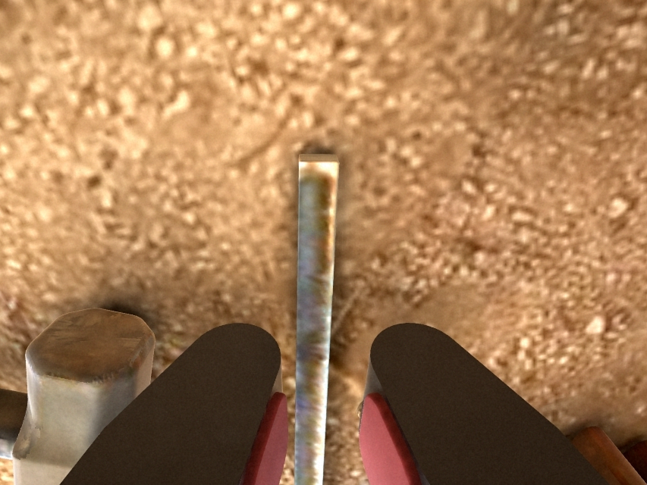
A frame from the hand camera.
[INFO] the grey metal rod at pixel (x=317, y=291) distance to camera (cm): 13
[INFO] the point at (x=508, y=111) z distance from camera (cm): 12
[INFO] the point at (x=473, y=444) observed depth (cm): 9
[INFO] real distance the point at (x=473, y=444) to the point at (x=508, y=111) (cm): 9
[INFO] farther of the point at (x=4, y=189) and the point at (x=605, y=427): point at (x=605, y=427)
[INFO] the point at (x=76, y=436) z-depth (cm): 12
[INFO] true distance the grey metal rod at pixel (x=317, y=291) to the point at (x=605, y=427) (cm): 14
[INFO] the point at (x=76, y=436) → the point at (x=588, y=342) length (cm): 17
